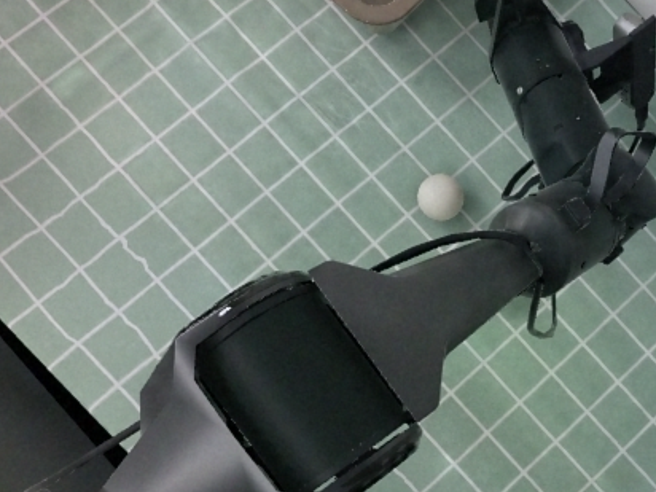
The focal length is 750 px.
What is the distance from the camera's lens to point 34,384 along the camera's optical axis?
1.216 m

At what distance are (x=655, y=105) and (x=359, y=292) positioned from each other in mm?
479

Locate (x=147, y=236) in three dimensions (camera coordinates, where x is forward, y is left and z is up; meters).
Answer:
(0.700, 0.146, 0.005)

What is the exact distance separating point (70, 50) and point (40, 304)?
223 millimetres

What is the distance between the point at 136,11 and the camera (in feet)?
2.433

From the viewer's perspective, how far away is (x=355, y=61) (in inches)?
28.08

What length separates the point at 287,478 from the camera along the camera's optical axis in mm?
308

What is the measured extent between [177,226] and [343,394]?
16.56 inches

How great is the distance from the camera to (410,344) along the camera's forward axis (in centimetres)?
32.4

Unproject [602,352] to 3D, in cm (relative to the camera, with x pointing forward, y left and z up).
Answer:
(63.3, -24.5, -9.5)

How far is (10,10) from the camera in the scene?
754 millimetres

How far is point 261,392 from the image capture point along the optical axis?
1.008 feet

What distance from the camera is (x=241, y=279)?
0.684 metres

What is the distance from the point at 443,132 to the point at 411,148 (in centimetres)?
3.3

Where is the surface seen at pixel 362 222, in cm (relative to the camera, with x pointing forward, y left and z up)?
(68.2, -3.4, 2.0)

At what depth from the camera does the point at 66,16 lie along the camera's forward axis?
74.8 centimetres
